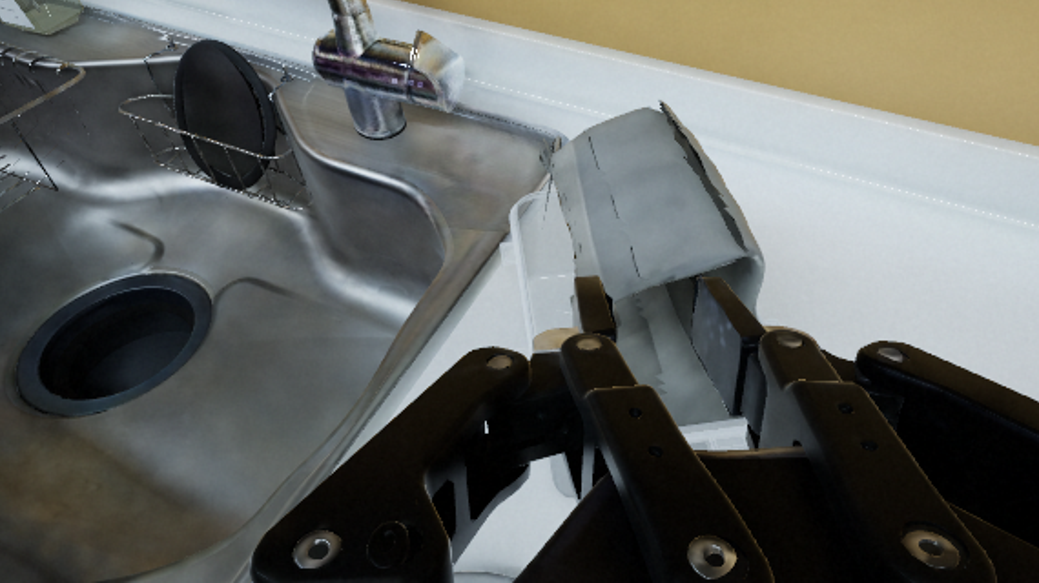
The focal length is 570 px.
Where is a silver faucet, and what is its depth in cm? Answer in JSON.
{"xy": [358, 39], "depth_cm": 48.6}
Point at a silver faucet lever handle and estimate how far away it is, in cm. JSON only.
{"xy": [429, 53], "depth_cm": 42.9}
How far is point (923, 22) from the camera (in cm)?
43.0
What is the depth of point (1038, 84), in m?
0.426
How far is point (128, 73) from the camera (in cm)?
66.3
